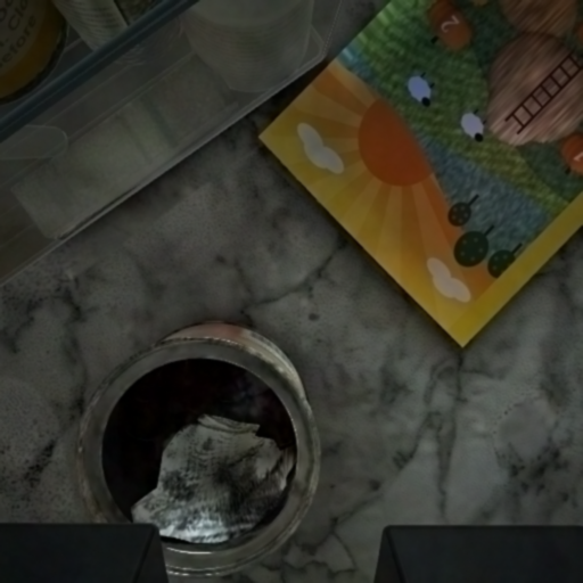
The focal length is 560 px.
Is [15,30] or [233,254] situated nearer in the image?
[15,30]

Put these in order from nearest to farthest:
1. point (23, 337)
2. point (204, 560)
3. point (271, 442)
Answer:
point (204, 560), point (271, 442), point (23, 337)

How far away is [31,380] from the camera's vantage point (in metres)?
0.254

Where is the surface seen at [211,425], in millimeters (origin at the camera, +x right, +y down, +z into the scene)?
(-31, 51, 213)

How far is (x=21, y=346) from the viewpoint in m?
0.253

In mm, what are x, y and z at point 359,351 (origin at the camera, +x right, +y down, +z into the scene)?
(31, 28, 258)

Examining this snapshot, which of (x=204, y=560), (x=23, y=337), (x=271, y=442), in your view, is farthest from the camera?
(x=23, y=337)

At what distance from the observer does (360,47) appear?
0.760ft

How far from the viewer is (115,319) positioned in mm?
254

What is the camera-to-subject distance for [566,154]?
0.249 m

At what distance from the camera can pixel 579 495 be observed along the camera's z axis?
0.264 meters

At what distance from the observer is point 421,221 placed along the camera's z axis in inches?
9.67

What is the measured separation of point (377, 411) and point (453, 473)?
1.84 inches

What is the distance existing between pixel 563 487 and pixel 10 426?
0.259 meters

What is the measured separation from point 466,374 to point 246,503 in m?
0.118

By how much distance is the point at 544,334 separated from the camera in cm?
26.0

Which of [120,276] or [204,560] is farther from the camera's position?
[120,276]

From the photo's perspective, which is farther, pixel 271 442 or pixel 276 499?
pixel 271 442

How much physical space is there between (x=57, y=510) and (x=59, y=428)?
38 mm

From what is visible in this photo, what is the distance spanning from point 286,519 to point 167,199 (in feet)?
0.476

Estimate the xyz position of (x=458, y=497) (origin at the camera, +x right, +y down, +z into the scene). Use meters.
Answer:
(0.079, 0.097, 0.262)

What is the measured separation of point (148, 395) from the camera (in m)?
0.233

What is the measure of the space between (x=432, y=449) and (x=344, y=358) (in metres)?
0.060
